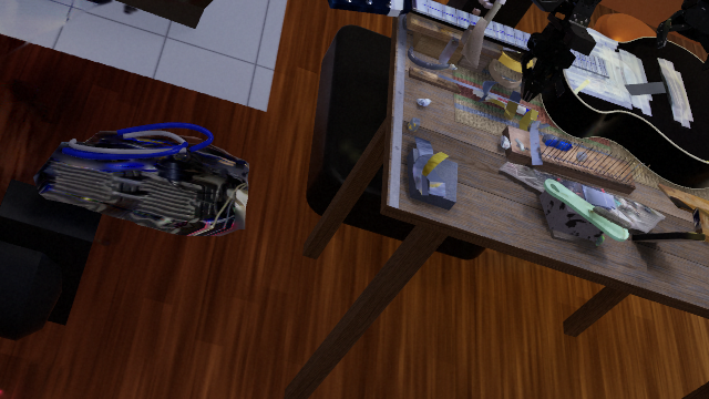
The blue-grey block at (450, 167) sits 5ft from the camera.
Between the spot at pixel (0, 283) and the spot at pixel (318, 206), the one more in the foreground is the spot at pixel (0, 283).
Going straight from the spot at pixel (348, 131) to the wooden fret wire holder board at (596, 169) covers 3ft.
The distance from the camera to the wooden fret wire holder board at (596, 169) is 6ft.
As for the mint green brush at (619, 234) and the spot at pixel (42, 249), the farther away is the spot at pixel (42, 249).
